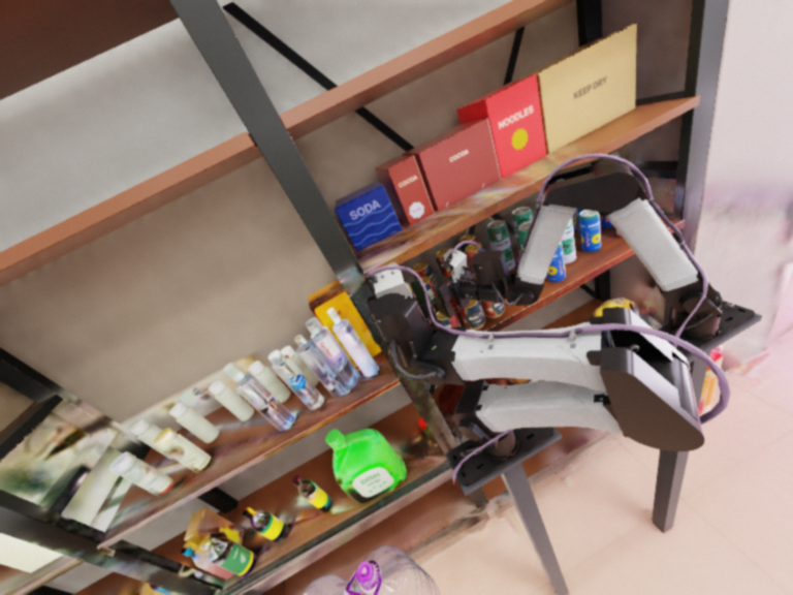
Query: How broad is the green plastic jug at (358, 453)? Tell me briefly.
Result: The green plastic jug at (358, 453): about 218 mm.
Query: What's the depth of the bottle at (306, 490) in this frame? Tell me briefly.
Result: 1031 mm from the camera.
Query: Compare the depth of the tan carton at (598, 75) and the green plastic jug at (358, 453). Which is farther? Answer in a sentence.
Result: The more distant is the green plastic jug.
